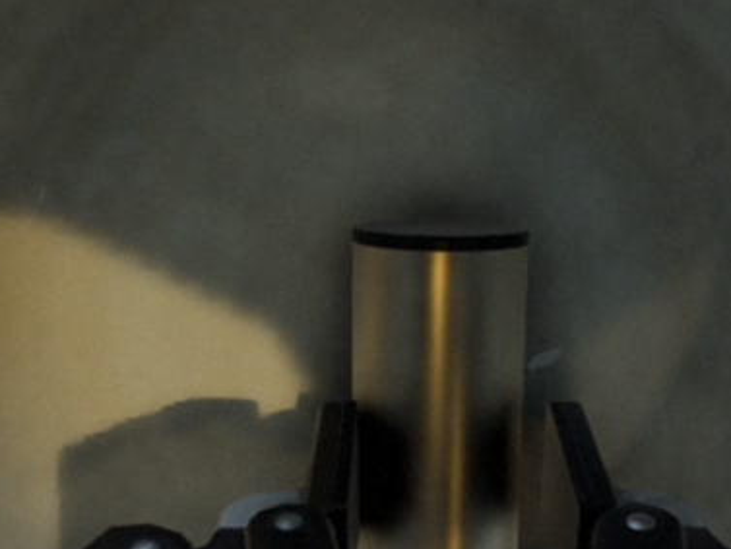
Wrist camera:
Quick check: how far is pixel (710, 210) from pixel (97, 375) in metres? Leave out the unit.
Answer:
0.119
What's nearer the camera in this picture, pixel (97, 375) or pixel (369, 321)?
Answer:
pixel (369, 321)
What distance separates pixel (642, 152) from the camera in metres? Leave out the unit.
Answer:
0.195
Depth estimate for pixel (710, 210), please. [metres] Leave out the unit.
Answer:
0.194
